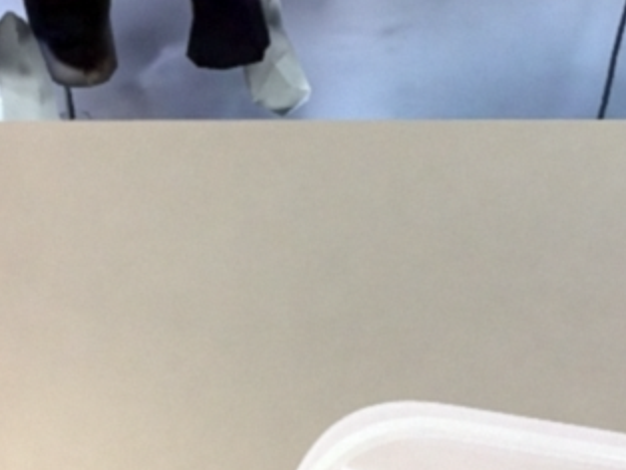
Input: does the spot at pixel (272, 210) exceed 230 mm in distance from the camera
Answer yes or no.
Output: yes
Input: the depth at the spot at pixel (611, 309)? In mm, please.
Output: I'd estimate 403 mm.
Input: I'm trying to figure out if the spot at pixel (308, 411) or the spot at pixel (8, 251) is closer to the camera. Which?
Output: That would be the spot at pixel (308, 411).
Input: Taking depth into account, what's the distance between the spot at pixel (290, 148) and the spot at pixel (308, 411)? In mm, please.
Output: About 111 mm apart.
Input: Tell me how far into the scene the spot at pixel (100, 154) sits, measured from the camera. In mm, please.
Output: About 487 mm.
